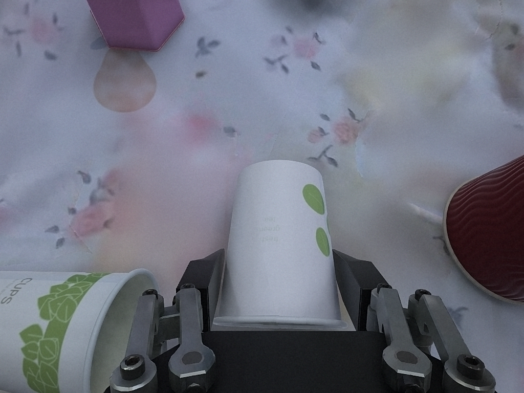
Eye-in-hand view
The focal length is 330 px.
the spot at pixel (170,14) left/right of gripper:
Left.
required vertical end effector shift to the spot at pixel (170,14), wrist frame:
Up: 15.2 cm.
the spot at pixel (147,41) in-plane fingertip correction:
Left: 9.3 cm and up: 13.2 cm.
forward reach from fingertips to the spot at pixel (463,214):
1.7 cm.
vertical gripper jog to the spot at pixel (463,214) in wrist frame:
Up: 1.8 cm.
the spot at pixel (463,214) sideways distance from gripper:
Right: 11.6 cm.
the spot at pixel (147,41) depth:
23.9 cm.
